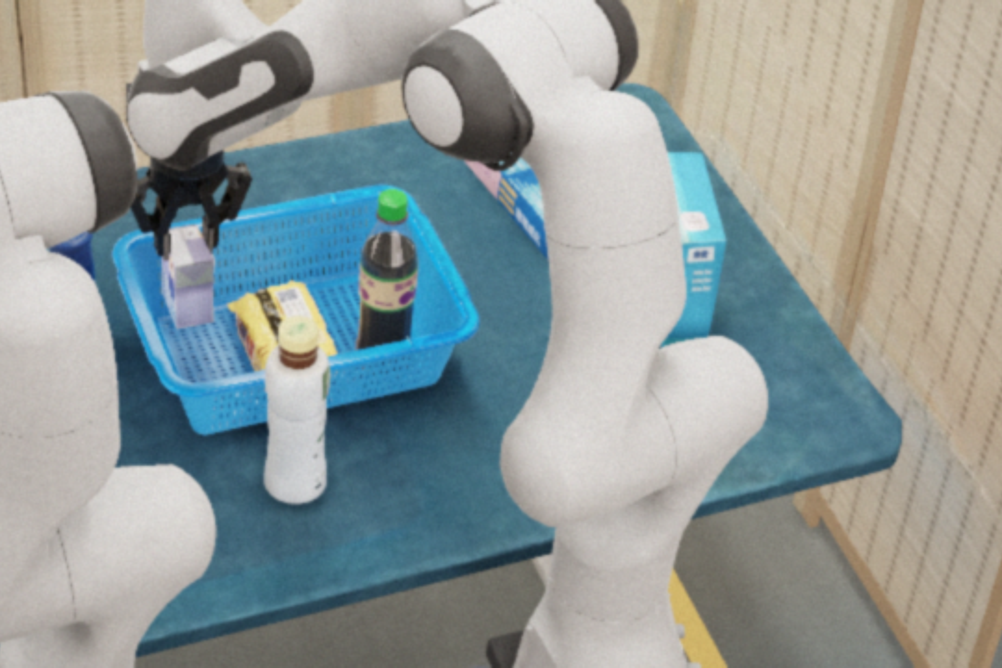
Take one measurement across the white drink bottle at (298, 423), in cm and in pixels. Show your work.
Actual size ~ 5.5 cm
Endpoints: (269, 423), (324, 424)
Size in the image = sqrt((324 - 269)**2 + (424 - 423)**2) = 55 px
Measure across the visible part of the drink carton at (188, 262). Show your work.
Actual size ~ 10.9 cm
Endpoints: (188, 224), (188, 326)
Size in the image = 326 - 224 = 102 px
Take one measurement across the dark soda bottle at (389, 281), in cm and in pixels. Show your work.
Actual size ~ 6.1 cm
Endpoints: (360, 279), (417, 283)
Size in the image = sqrt((417 - 360)**2 + (283 - 279)**2) = 57 px
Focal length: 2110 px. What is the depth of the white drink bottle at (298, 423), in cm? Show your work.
Distance = focal length * actual size / size in the image = 2110 * 5.5 / 55 = 211.0 cm
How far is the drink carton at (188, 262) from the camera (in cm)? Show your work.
Distance = focal length * actual size / size in the image = 2110 * 10.9 / 102 = 225.5 cm
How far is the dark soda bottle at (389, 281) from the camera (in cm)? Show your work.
Distance = focal length * actual size / size in the image = 2110 * 6.1 / 57 = 225.8 cm
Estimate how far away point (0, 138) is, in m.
1.45
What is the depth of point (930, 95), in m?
2.63
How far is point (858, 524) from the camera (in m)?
3.06
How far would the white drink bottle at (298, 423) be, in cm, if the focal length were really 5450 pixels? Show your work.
Distance = focal length * actual size / size in the image = 5450 * 5.5 / 55 = 545.0 cm
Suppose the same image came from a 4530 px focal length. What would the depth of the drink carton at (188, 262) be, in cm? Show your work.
Distance = focal length * actual size / size in the image = 4530 * 10.9 / 102 = 484.1 cm
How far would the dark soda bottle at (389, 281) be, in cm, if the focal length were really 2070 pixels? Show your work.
Distance = focal length * actual size / size in the image = 2070 * 6.1 / 57 = 221.5 cm
